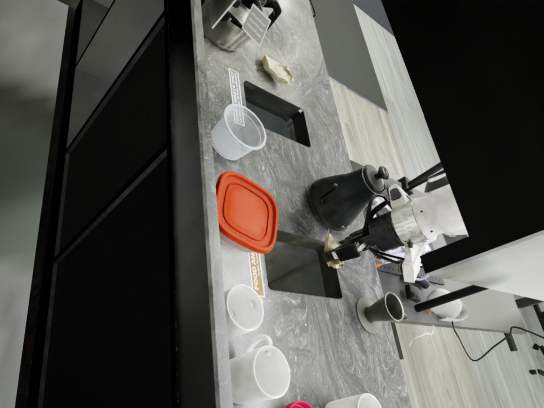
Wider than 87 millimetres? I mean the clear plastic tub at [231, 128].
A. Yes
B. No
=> A. Yes
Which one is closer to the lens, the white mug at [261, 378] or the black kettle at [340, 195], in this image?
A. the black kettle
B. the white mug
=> B. the white mug
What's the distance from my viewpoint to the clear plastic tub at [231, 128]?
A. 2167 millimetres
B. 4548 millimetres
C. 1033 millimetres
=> C. 1033 millimetres
